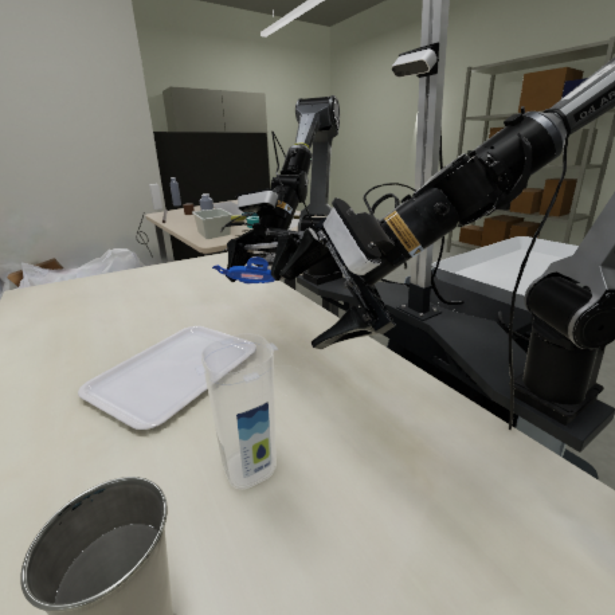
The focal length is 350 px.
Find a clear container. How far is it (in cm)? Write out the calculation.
Pixel: (224, 364)
Edge pixels: (234, 487), (236, 334)
Apparent span = sqrt((236 - 234)^2 + (487 - 334)^2) = 153 px
True span ≈ 17.7 cm
Distance from the camera = focal length * true span / apparent span = 350 * 17.7 / 153 = 40.5 cm
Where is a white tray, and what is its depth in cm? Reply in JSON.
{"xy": [160, 373], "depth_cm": 62.0}
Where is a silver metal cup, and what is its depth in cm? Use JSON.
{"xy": [77, 559], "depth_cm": 27.2}
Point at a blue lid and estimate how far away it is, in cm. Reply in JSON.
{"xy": [250, 277], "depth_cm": 60.8}
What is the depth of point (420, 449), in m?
0.462
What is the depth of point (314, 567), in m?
0.334
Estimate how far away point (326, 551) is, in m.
0.347
